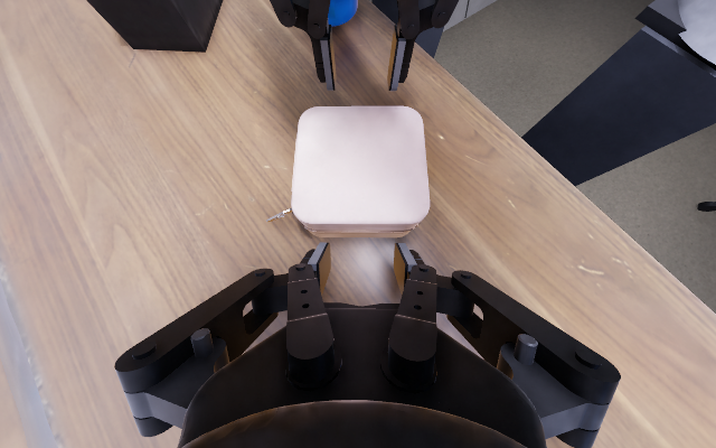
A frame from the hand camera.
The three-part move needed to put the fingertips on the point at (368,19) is 1cm right, 23cm up and 18cm forward.
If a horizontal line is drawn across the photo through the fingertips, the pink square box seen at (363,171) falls above it.
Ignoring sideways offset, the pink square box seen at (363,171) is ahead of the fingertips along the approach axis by 2cm.
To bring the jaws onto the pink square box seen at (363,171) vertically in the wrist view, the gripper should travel 6cm up.
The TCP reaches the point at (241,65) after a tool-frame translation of 14cm left, 17cm up and 15cm forward.
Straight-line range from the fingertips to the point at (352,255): 4cm.
